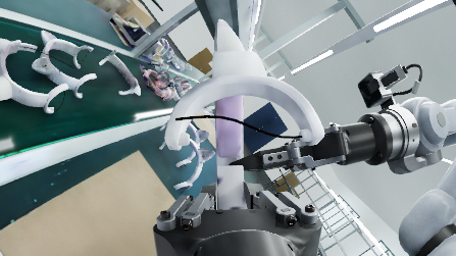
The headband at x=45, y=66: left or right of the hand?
left
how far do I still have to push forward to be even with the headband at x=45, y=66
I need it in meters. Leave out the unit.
0.169
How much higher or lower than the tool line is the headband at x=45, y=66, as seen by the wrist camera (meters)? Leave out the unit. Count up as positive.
0.180
